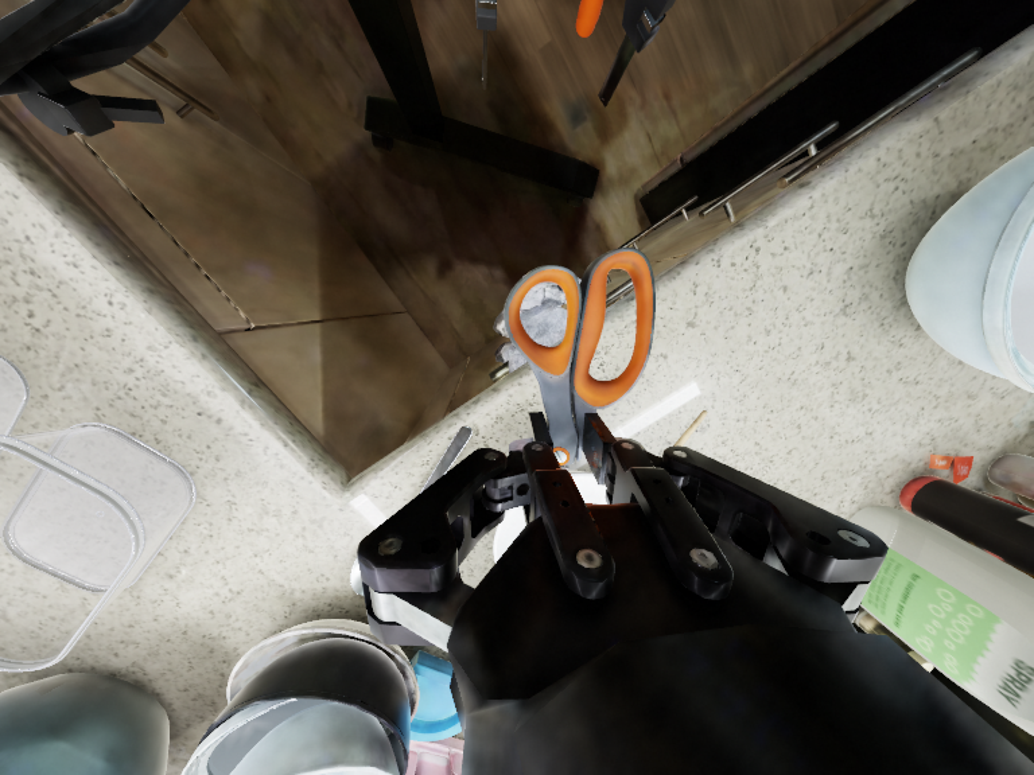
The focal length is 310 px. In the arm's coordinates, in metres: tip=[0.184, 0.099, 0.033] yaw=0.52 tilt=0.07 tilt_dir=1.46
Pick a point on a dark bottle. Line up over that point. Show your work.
Dark bottle: at (1014, 544)
Where the gripper would land: (559, 423)
Error right in the image: about 0.386 m
Error up in the image: about -0.115 m
Image right, in the arm's axes = (cos(yaw), sin(yaw)) = (cos(0.52), sin(0.52)) = (0.868, 0.497)
Image up, in the arm's axes = (-sin(yaw), cos(yaw)) = (-0.497, 0.868)
Move = error right * image right + error up * image up = 0.386 * (0.868, 0.497) + (-0.115) * (-0.497, 0.868) = (0.392, 0.092) m
Goal = tip + move = (0.184, 0.099) + (0.392, 0.092) = (0.576, 0.191) m
Distance to move = sqrt(0.392^2 + 0.092^2) = 0.403 m
Lined up before the move (within 0.02 m)? 0.403 >= 0.02, so no
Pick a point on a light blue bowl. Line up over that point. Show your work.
Light blue bowl: at (966, 257)
Where the gripper would land: (559, 423)
Error right in the image: about 0.267 m
Error up in the image: about 0.100 m
Image right, in the arm's axes = (cos(yaw), sin(yaw)) = (cos(0.52), sin(0.52)) = (0.868, 0.497)
Image up, in the arm's axes = (-sin(yaw), cos(yaw)) = (-0.497, 0.868)
Move = error right * image right + error up * image up = 0.267 * (0.868, 0.497) + 0.100 * (-0.497, 0.868) = (0.182, 0.219) m
Goal = tip + move = (0.184, 0.099) + (0.182, 0.219) = (0.366, 0.318) m
Distance to move = sqrt(0.182^2 + 0.219^2) = 0.285 m
Lined up before the move (within 0.02 m)? 0.285 >= 0.02, so no
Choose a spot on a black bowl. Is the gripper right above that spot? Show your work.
Black bowl: at (311, 674)
Where the gripper would land: (559, 423)
Error right in the image: about -0.187 m
Error up in the image: about -0.235 m
Image right, in the arm's axes = (cos(yaw), sin(yaw)) = (cos(0.52), sin(0.52)) = (0.868, 0.497)
Image up, in the arm's axes = (-sin(yaw), cos(yaw)) = (-0.497, 0.868)
Move = error right * image right + error up * image up = -0.187 * (0.868, 0.497) + (-0.235) * (-0.497, 0.868) = (-0.046, -0.297) m
Goal = tip + move = (0.184, 0.099) + (-0.046, -0.297) = (0.138, -0.198) m
Distance to move = sqrt((-0.046)^2 + (-0.297)^2) = 0.301 m
Lined up (within 0.02 m)? 0.301 >= 0.02, so no
